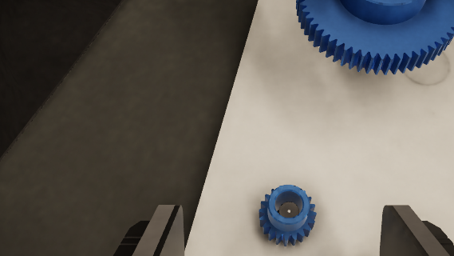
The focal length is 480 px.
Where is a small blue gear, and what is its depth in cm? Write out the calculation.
Location: (272, 205)
Endpoints: (259, 217), (316, 213)
Size in the image = sqrt((316 - 259)^2 + (217 - 213)^2) = 57 px
True size: about 2.2 cm
Depth = focal length * true size / size in the image = 480 * 2.2 / 57 = 18.5 cm
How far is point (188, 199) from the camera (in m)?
0.205
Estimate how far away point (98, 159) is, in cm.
21.4
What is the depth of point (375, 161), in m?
0.204
